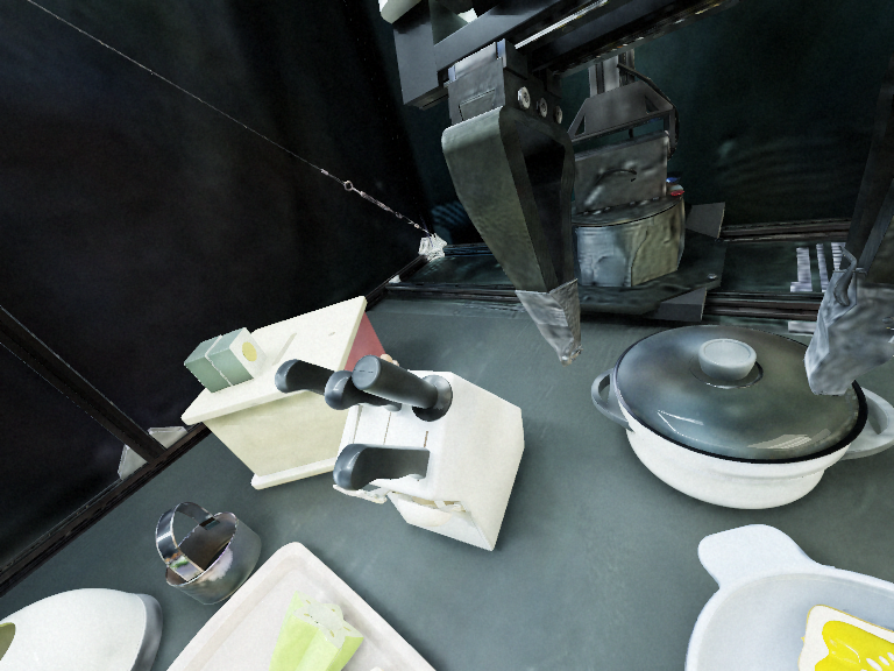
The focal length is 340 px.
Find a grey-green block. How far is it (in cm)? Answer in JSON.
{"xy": [226, 355], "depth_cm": 29.3}
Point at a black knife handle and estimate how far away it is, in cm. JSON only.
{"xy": [318, 380], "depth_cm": 17.7}
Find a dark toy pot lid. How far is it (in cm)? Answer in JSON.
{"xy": [754, 388], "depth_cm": 19.2}
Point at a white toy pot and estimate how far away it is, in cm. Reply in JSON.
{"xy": [721, 479], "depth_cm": 19.7}
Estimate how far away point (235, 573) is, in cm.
26.7
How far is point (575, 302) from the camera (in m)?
0.118
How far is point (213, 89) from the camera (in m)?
0.447
